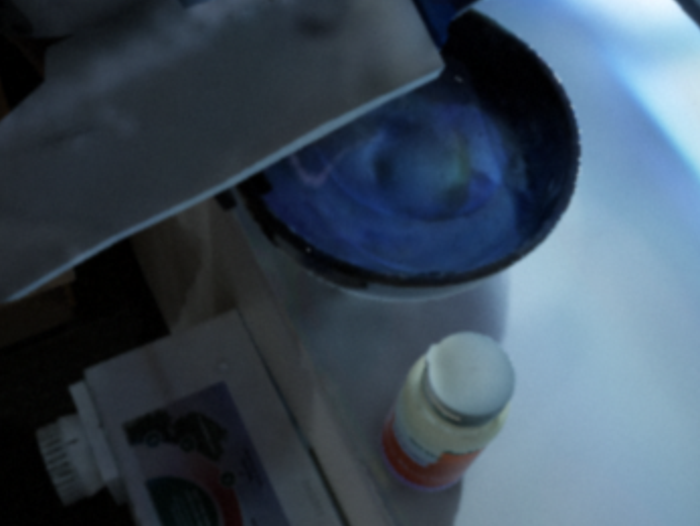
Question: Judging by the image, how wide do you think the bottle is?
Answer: around 4.6 cm

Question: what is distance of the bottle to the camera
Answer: around 40.9 cm

